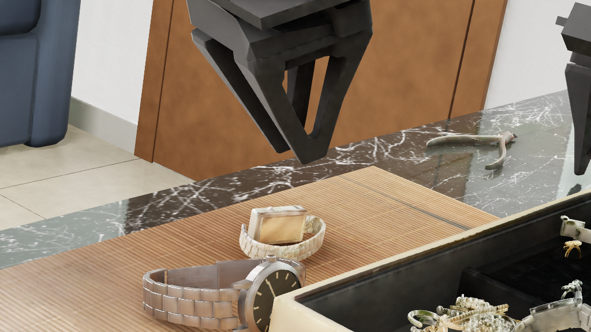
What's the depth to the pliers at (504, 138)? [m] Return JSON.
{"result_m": 0.891}
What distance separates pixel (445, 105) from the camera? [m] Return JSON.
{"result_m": 2.383}
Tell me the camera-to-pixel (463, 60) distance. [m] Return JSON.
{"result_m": 2.341}
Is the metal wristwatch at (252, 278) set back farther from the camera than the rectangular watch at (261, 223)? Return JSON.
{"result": false}
